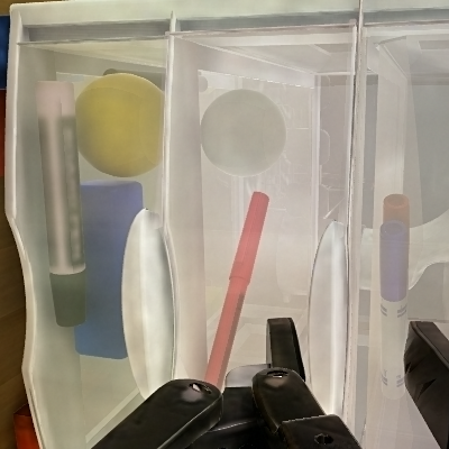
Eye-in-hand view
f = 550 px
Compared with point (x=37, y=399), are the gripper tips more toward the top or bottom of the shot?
top

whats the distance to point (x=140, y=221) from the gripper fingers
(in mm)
106 millimeters

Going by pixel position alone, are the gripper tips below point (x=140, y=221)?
yes

